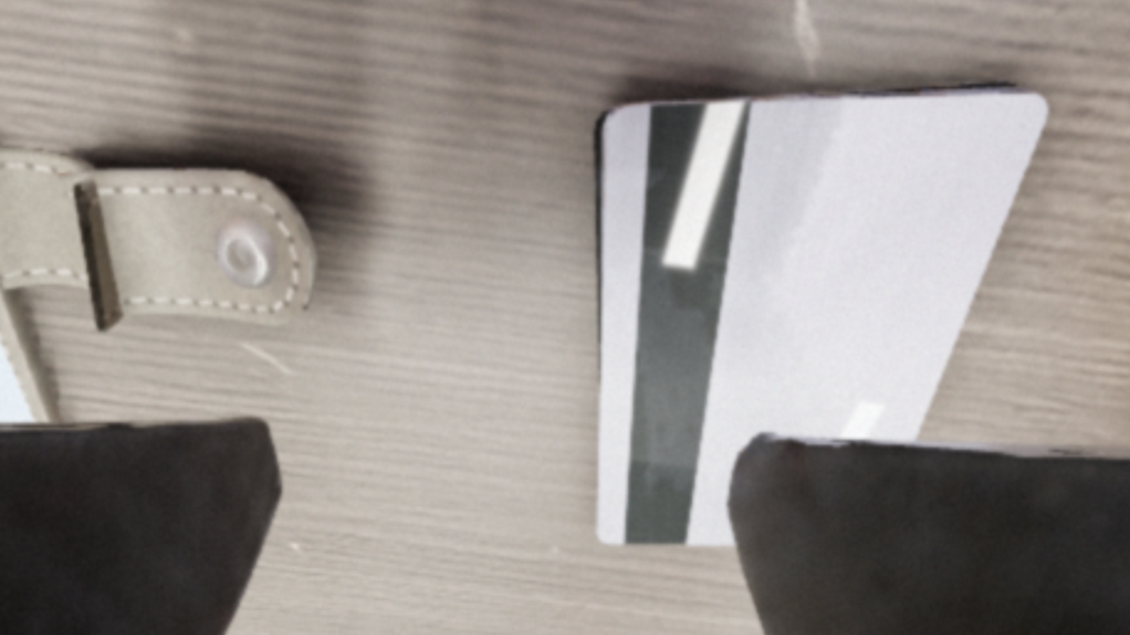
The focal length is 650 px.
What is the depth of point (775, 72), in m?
0.083
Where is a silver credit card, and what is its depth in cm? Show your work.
Location: (723, 273)
Endpoints: (603, 312), (964, 321)
Size in pixels = √((964 − 603)² + (321 − 312)²) = 361 px
Physical size ≈ 5.4 cm
Depth = focal length × physical size ÷ size in pixels = 650 × 5.4 ÷ 361 = 9.7 cm
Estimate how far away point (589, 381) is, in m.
0.113
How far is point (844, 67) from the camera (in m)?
0.082
